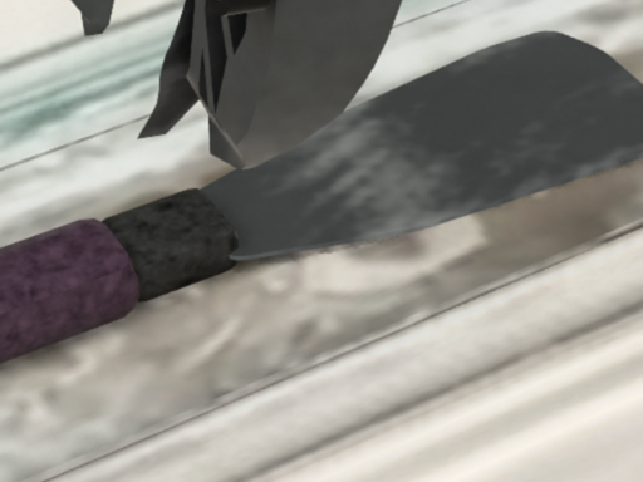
How far is point x=641, y=404 from where the picture was taken, in millimeters?
Answer:
362 mm
Point x=196, y=235: less than 300 mm from camera?
Answer:
no
how far away is point x=589, y=97 from the camera in this shot
[millimeters]
Answer:
461 mm
Point x=278, y=180 is less than 900 mm from camera, true?
Answer:
yes
I'd like the distance from the camera to point x=128, y=222. [millimeters]
Answer:
427 mm
Point x=471, y=360 is how far from point x=278, y=180, in millimeters?
Answer:
69 mm
At what distance from the camera does point x=471, y=360 appear, in millimeters?
Answer:
392 mm
Camera distance of point x=595, y=280, in millimeters?
Answer:
404 mm
